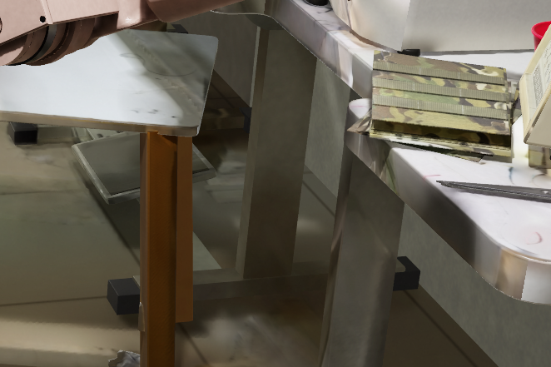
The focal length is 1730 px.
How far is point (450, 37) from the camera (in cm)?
182.7
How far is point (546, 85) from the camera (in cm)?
158.3
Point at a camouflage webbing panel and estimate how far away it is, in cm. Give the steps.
Location: (419, 90)
Endpoints: (373, 84), (505, 100)
Apparent span = √((505 - 373)² + (100 - 84)²) = 133 px
True span ≈ 12.7 cm
Depth = focal length · true span / apparent span = 1730 · 12.7 / 133 = 165.2 cm
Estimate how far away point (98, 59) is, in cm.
244.5
